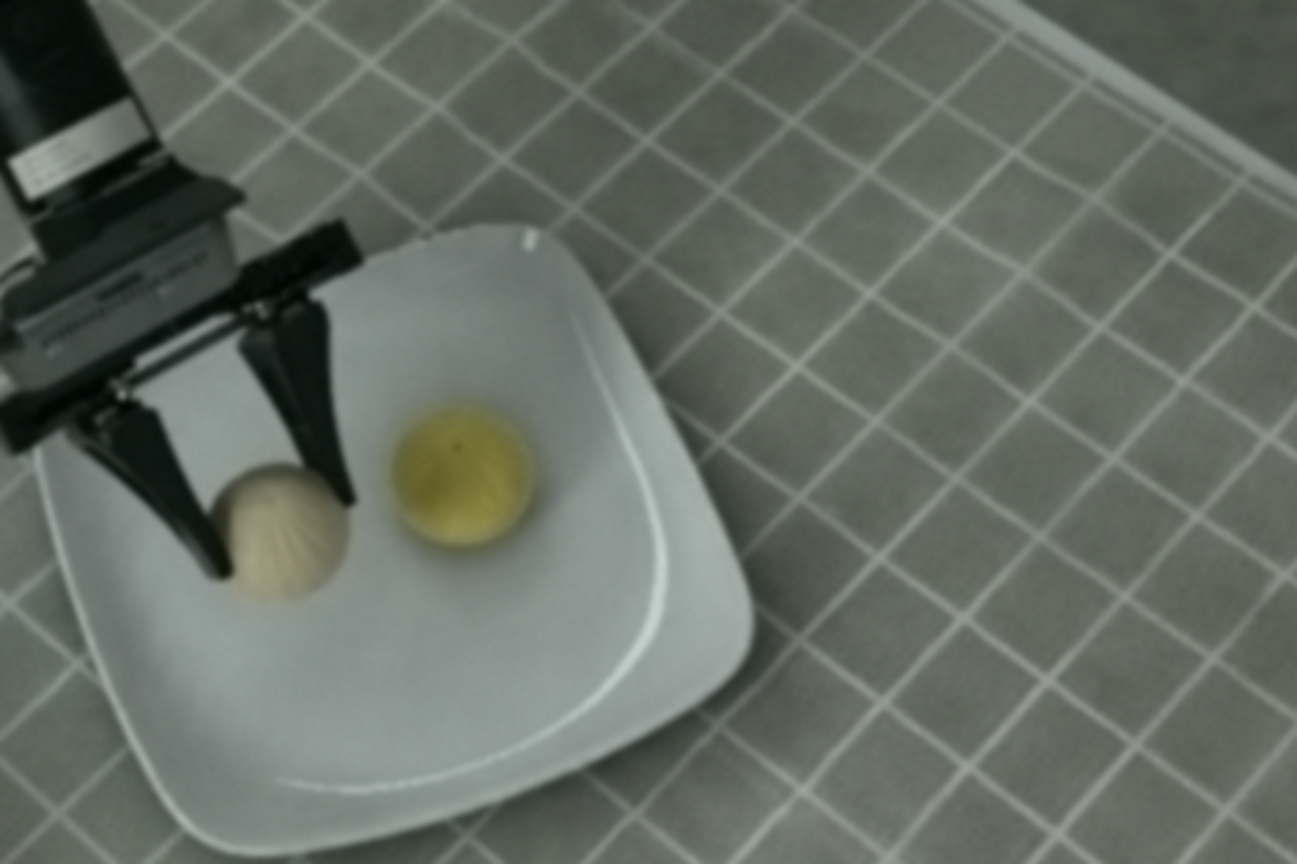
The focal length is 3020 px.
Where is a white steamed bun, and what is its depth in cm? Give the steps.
Position in the image: (275, 506)
Edge pixels: (268, 464), (297, 600)
Size in pixels = √((297 - 268)² + (600 - 464)²) = 139 px
Physical size ≈ 4.9 cm
Depth = focal length · physical size / size in pixels = 3020 · 4.9 / 139 = 106.5 cm
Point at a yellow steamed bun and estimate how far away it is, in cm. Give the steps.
Position in the image: (462, 462)
Edge pixels: (389, 474), (531, 474)
Size in pixels = 531 - 389 = 142 px
Physical size ≈ 5.4 cm
Depth = focal length · physical size / size in pixels = 3020 · 5.4 / 142 = 114.8 cm
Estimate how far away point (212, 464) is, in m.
1.180
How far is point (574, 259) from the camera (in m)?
1.197
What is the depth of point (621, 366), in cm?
118.1
